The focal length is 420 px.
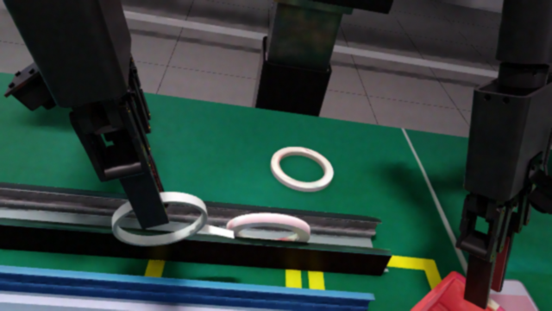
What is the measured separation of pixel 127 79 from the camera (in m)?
0.250

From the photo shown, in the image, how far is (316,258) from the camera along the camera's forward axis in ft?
1.702

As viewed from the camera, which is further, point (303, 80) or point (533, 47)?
point (303, 80)

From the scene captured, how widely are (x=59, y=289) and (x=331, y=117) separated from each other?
195.0cm

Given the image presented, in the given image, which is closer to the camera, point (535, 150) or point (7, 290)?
point (535, 150)

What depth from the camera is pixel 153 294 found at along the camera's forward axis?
45.0 centimetres

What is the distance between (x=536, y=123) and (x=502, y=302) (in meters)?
0.297

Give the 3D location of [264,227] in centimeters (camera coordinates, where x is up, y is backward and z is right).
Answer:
(-9.9, -57.3, -1.6)

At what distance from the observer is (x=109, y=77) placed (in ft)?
0.756

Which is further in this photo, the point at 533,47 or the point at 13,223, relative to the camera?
the point at 13,223

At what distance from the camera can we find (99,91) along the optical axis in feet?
0.765

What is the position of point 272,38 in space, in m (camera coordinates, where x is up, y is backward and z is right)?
(0.253, -0.903, -0.008)

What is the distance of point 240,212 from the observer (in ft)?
1.813

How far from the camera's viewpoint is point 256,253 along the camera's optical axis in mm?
507

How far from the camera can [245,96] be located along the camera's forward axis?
229.7 cm

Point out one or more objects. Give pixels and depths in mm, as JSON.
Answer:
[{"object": "white tape roll", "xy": [191, 201], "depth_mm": 360}]

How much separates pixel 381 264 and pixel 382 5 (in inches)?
21.54

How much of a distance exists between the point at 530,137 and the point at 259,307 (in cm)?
32.8
